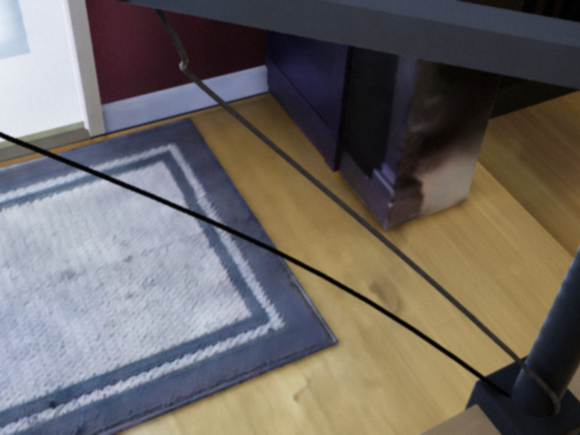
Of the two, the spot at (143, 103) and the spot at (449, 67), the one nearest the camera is the spot at (449, 67).
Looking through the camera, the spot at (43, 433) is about 4 ft away.
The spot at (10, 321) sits 5 ft from the camera.
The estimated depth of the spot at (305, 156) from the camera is 6 ft.
